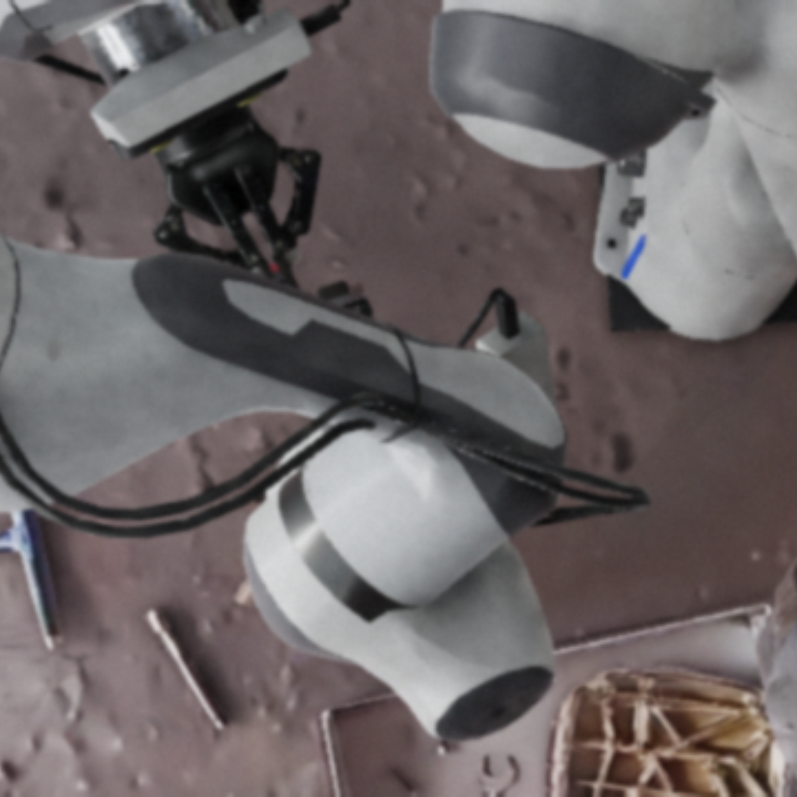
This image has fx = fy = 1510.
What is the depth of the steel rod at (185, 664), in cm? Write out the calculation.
Physical size: about 10.3 cm
Edges: (149, 611), (225, 724)
Apparent size = sqrt((225 - 149)^2 + (724 - 611)^2) = 136 px
Depth = focal length * physical size / apparent size = 1510 * 10.3 / 136 = 114.4 cm
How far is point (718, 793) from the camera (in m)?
1.132
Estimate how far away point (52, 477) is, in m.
0.607
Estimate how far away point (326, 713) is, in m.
1.093
